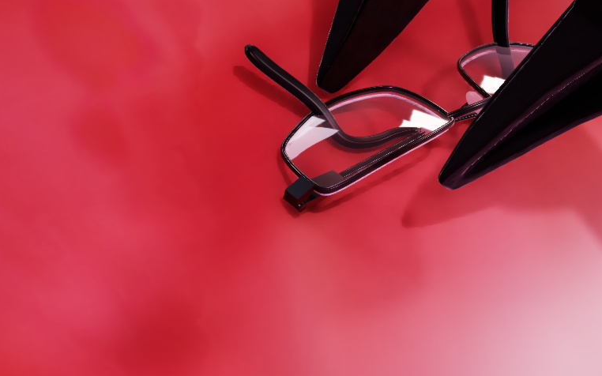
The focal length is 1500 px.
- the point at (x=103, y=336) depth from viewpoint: 35.0 cm
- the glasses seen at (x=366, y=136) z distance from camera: 40.3 cm
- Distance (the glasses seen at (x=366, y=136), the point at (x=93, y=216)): 8.0 cm
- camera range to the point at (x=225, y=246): 37.9 cm
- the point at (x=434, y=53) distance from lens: 45.1 cm
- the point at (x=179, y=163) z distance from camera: 38.7 cm
